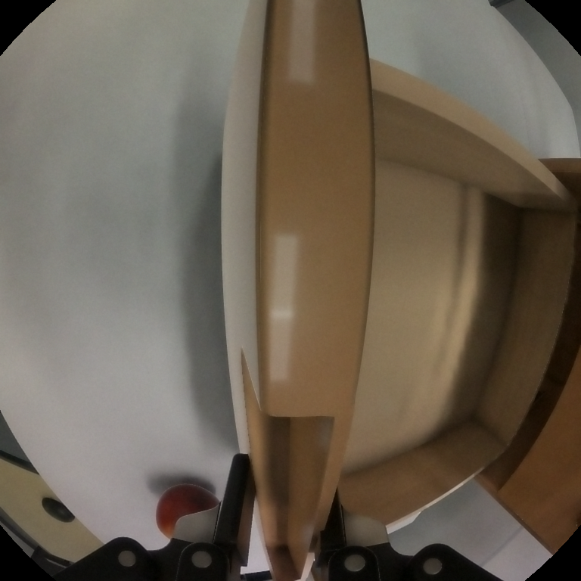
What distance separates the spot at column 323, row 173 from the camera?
25mm
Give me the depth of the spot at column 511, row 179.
109mm
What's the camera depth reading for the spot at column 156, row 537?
252mm
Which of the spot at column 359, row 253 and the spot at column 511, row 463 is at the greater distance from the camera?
The spot at column 511, row 463
